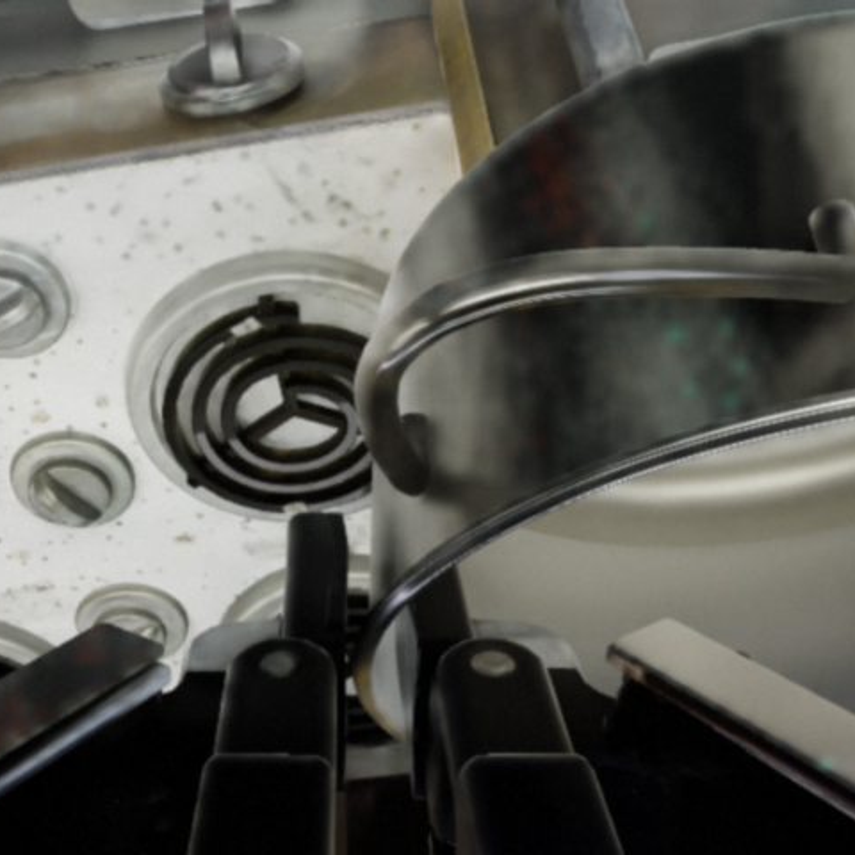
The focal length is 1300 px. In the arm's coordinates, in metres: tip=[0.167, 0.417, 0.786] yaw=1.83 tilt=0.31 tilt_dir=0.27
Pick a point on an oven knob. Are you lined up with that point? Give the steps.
Oven knob: pixel (205, 73)
Where the gripper would land: above the image
Offset right in the image ≈ -0.048 m
Offset up in the image ≈ -0.079 m
Image right, in the arm's axes = (cos(yaw), sin(yaw)) = (cos(1.83), sin(1.83)) = (-0.256, 0.967)
Image up, in the arm's axes = (-sin(yaw), cos(yaw)) = (-0.967, -0.256)
Move = offset right × image right + offset up × image up = -0.048 × (-0.256, 0.967) + (-0.079) × (-0.967, -0.256) = (0.089, -0.026) m
Target = tip + move = (0.167, 0.417) + (0.089, -0.026) = (0.256, 0.391) m
Distance to move = √(0.089² + (-0.026)²) = 0.093 m
Lined up (within 0.02 m)? 0.093 ≥ 0.02, so no
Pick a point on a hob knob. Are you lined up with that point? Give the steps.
Hob knob: pixel (56, 499)
Where the gripper would land: above the image
Offset right in the image ≈ -0.115 m
Offset up in the image ≈ -0.238 m
Image right, in the arm's axes = (cos(yaw), sin(yaw)) = (cos(1.83), sin(1.83)) = (-0.256, 0.967)
Image up, in the arm's axes = (-sin(yaw), cos(yaw)) = (-0.967, -0.256)
Move = offset right × image right + offset up × image up = -0.115 × (-0.256, 0.967) + (-0.238) × (-0.967, -0.256) = (0.260, -0.050) m
Target = tip + move = (0.167, 0.417) + (0.260, -0.050) = (0.427, 0.367) m
Distance to move = √(0.260² + (-0.050)²) = 0.265 m
Lined up (within 0.02 m)? 0.265 ≥ 0.02, so no
